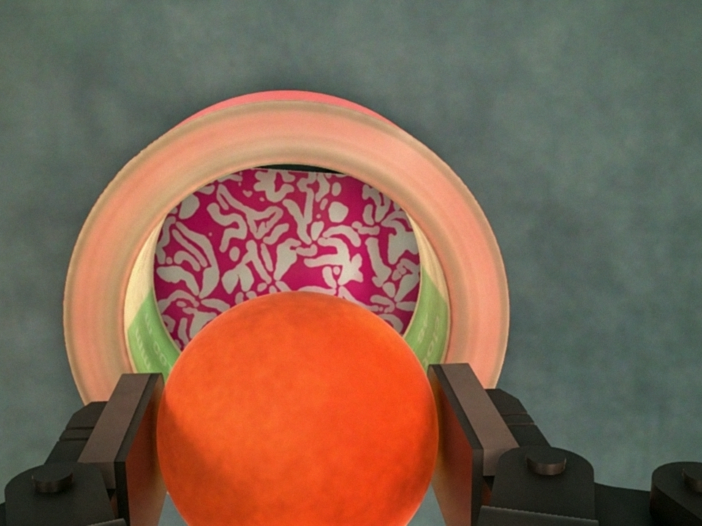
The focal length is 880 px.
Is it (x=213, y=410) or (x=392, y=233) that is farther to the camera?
(x=392, y=233)

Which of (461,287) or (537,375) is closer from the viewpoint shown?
(461,287)

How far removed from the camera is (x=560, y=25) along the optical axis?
0.23 meters

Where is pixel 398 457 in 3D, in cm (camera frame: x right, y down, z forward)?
(0.7, 3.0, 13.3)

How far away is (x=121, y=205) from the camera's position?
187 mm

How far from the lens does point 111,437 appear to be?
125mm

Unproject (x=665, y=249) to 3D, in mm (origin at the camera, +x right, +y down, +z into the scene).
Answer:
(88, -4, 249)

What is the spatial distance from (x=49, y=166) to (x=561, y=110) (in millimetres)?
138

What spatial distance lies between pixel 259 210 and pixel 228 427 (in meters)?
0.11

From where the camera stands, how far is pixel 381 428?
0.13 m

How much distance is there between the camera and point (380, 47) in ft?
0.75

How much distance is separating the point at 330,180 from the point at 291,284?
3.1cm

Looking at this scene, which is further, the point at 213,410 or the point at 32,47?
the point at 32,47

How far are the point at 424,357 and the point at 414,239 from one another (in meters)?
0.04

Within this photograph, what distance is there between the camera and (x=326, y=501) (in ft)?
0.42

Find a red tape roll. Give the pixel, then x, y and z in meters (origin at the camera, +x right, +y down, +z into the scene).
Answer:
(452,269), at (0.022, 0.002, 0.196)

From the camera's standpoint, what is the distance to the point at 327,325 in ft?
0.45

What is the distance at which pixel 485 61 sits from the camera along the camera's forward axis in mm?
233
